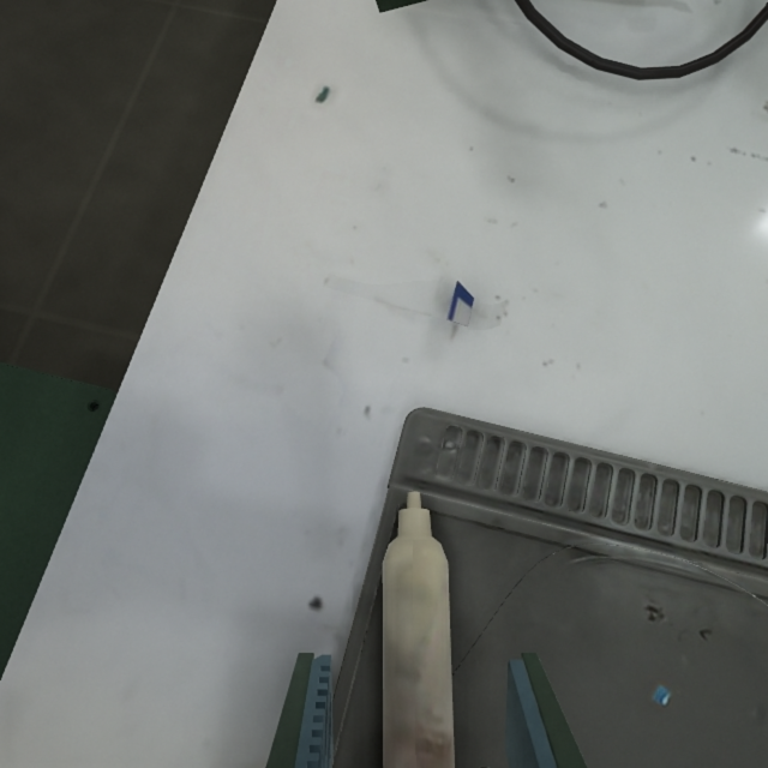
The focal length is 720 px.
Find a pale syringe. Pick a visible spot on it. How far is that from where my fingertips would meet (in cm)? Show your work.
Where the fingertips would meet: at (417, 703), depth ≈ 16.1 cm
Pale syringe: at (424, 725), depth ≈ 17.3 cm
Forward = object depth - fingertip depth = 17.3 - 16.1 = 1.2 cm
Right of the fingertips ≈ 0.2 cm
Down from the fingertips ≈ 1.1 cm
Distance = √(forward² + right² + down²) = √(1.2² + 0.2² + 1.1²) = 1.6 cm
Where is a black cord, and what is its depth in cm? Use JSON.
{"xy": [637, 75], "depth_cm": 24.1}
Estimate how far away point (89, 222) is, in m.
1.091
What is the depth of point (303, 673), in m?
0.151
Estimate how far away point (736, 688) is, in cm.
19.3
